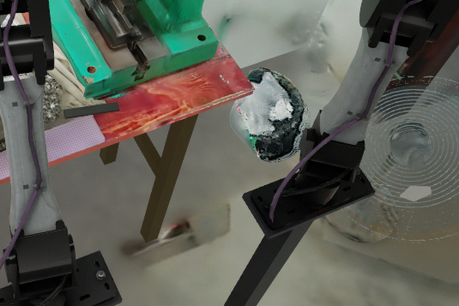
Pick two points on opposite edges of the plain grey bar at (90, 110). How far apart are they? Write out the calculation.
Real size ≈ 9.3 cm
Edges: (64, 114), (118, 106)
Size in pixels = √((118 − 64)² + (114 − 106)²) = 55 px
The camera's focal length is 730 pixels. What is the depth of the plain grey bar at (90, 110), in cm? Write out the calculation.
Depth = focal length × real size ÷ size in pixels = 730 × 9.3 ÷ 55 = 123.4 cm
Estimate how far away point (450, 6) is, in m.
0.868
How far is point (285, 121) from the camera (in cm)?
168.7
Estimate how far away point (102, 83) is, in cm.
123.0
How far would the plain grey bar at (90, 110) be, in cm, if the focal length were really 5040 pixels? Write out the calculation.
Depth = focal length × real size ÷ size in pixels = 5040 × 9.3 ÷ 55 = 852.2 cm
